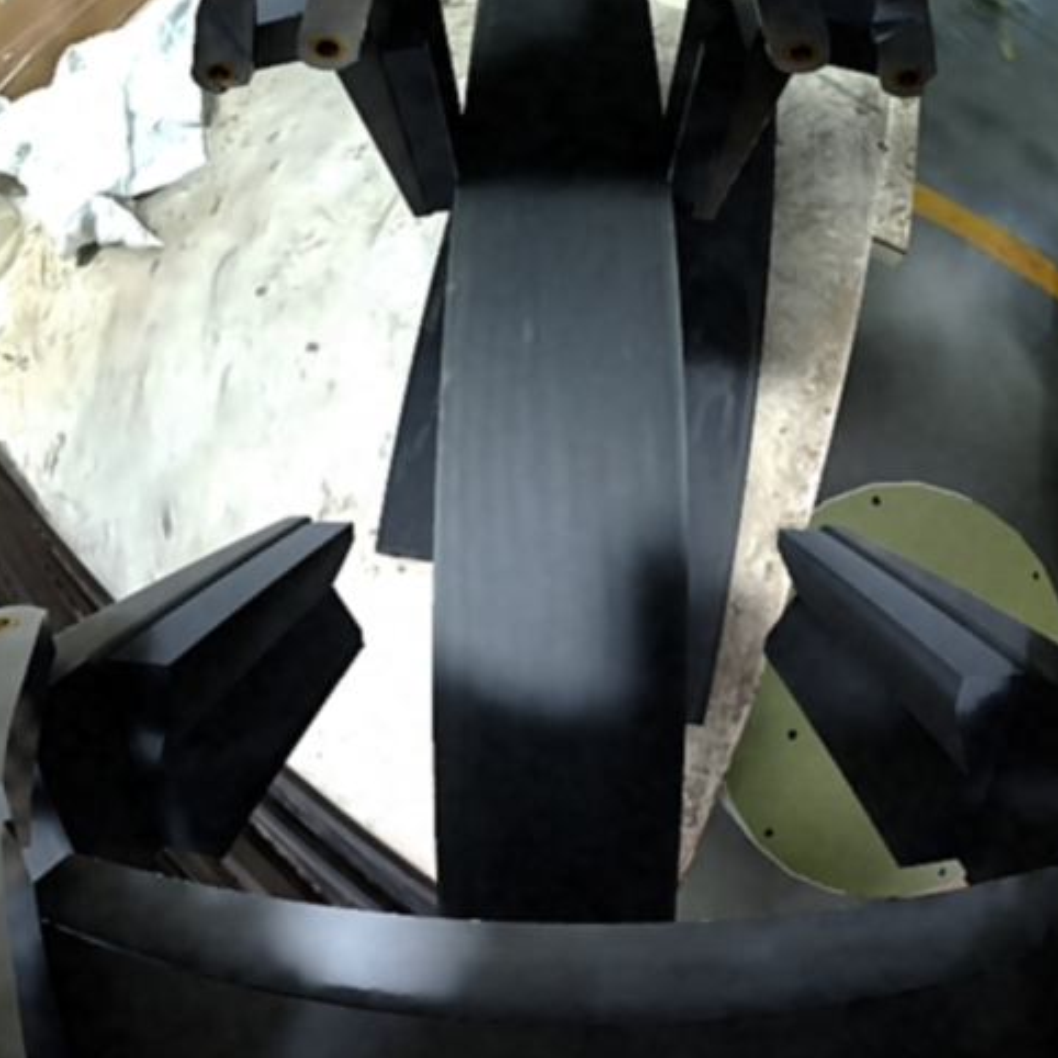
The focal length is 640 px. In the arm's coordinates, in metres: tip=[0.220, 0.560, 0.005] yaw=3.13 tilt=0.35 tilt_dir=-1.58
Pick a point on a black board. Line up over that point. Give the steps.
Black board: pixel (595, 635)
Where the gripper would land: (564, 575)
Error right in the image ~ 0.006 m
Error up in the image ~ -0.011 m
Image right, in the arm's axes = (cos(yaw), sin(yaw)) = (cos(3.13), sin(3.13)) = (-1.000, 0.012)
Image up, in the arm's axes = (-sin(yaw), cos(yaw)) = (-0.012, -1.000)
Move = error right * image right + error up * image up = 0.006 * (-1.000, 0.012) + (-0.011) * (-0.012, -1.000) = (-0.006, 0.011) m
Target = tip + move = (0.220, 0.560) + (-0.006, 0.011) = (0.214, 0.571) m
Distance to move = sqrt((-0.006)**2 + 0.011**2) = 0.013 m
Already lined up (within 0.02 m)? 0.013 < 0.02, so yes
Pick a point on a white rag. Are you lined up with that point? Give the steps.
White rag: pixel (64, 143)
Where the gripper would land: (564, 575)
Error right in the image ~ -0.306 m
Error up in the image ~ 0.265 m
Image right, in the arm's axes = (cos(yaw), sin(yaw)) = (cos(3.13), sin(3.13)) = (-1.000, 0.012)
Image up, in the arm's axes = (-sin(yaw), cos(yaw)) = (-0.012, -1.000)
Move = error right * image right + error up * image up = -0.306 * (-1.000, 0.012) + 0.265 * (-0.012, -1.000) = (0.303, -0.269) m
Target = tip + move = (0.220, 0.560) + (0.303, -0.269) = (0.523, 0.291) m
Distance to move = sqrt(0.303**2 + (-0.269)**2) = 0.405 m
Lined up (within 0.02 m)? 0.405 >= 0.02, so no
